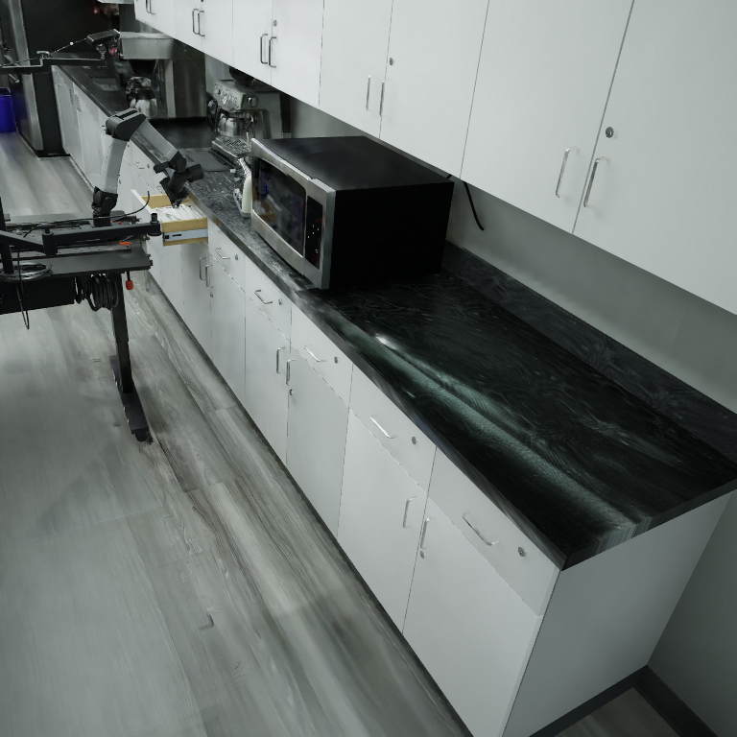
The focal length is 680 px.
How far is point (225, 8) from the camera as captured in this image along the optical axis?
114.84 inches

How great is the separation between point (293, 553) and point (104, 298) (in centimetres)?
114.5

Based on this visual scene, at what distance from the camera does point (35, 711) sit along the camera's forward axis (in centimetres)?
182.2

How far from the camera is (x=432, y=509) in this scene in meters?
1.71

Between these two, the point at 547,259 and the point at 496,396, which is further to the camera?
the point at 547,259

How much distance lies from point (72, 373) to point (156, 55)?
1.79m

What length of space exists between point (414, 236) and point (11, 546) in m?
1.70

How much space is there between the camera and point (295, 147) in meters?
2.36

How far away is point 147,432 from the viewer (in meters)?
2.87

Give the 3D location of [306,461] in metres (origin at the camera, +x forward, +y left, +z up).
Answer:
(2.396, 0.219, -0.327)

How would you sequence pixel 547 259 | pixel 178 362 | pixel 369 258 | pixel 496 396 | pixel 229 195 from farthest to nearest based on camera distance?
1. pixel 178 362
2. pixel 229 195
3. pixel 369 258
4. pixel 547 259
5. pixel 496 396

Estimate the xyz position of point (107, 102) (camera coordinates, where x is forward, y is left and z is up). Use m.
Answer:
(4.180, 1.607, 1.643)

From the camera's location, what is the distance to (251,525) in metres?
2.47

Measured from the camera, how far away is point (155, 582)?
2214 mm

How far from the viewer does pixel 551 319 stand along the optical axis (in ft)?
6.66

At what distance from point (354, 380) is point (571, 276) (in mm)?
691

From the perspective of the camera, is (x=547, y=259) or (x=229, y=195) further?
(x=229, y=195)
